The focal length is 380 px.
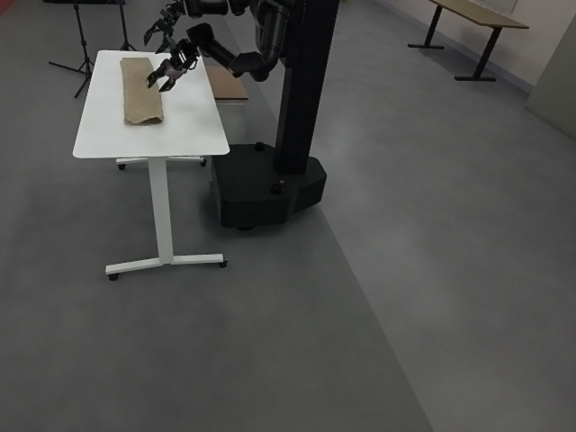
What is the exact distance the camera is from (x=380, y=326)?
6.560 ft

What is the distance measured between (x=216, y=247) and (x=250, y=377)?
0.818 meters

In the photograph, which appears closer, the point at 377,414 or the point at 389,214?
the point at 377,414

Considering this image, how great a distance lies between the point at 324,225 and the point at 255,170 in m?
0.597

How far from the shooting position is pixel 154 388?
1.616 metres

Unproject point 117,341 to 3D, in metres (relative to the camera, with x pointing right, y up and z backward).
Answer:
(-0.782, -0.575, -1.752)

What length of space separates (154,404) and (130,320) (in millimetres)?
437

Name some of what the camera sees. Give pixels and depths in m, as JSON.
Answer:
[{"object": "long tan towel", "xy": [137, 105], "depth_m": 1.799}]

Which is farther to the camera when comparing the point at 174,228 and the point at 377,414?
the point at 174,228

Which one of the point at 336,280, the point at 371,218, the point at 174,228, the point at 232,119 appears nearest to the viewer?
the point at 336,280

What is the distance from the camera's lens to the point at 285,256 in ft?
7.523

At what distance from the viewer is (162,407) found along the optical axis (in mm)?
1564

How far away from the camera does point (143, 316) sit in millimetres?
1866

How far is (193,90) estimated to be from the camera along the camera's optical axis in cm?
203.0

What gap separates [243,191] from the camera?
2170 mm

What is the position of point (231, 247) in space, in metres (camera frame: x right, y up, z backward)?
(-0.337, -0.186, -2.292)

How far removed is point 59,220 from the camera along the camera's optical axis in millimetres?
2273

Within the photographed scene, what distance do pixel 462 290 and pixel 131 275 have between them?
1883 mm
